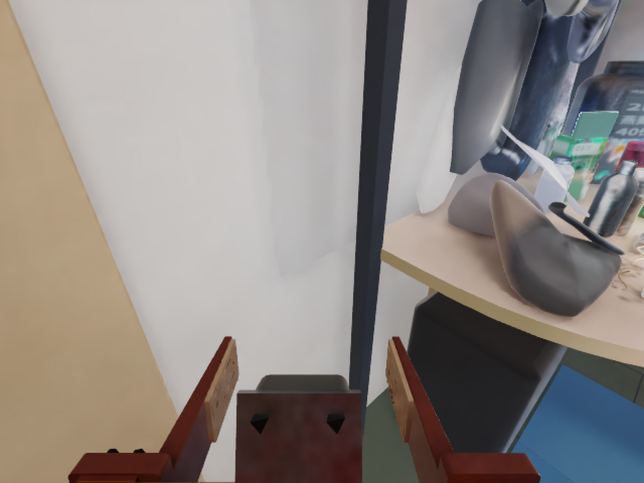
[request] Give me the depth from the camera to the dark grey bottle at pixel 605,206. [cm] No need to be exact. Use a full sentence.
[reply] The z-distance from the camera to the dark grey bottle at pixel 605,206 is 57 centimeters.
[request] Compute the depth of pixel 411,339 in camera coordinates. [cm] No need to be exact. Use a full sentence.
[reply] The z-distance from the camera to pixel 411,339 is 85 centimeters.
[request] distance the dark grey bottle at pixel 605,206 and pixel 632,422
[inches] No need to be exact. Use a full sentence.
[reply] The Euclidean distance from the dark grey bottle at pixel 605,206 to pixel 632,422 measures 37 inches.
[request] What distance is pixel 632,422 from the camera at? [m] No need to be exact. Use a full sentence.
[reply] Looking through the camera, pixel 632,422 is about 1.04 meters away.
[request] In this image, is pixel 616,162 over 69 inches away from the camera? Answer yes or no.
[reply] no
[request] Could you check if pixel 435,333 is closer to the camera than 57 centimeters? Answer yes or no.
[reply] no
